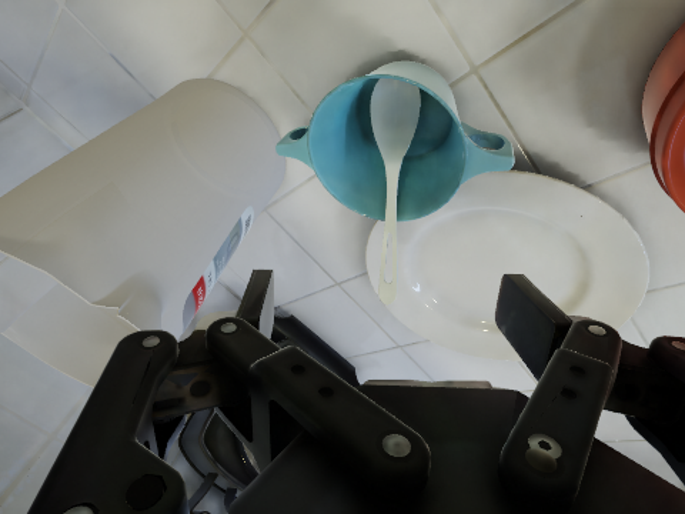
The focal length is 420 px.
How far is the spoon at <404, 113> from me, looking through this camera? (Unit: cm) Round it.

28 cm.

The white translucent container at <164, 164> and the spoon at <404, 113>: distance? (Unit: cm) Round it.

16 cm.

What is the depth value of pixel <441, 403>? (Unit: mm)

92 mm.

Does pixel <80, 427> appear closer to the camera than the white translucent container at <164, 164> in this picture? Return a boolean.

True

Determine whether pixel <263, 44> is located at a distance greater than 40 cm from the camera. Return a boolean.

False

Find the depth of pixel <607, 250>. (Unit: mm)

302 mm.

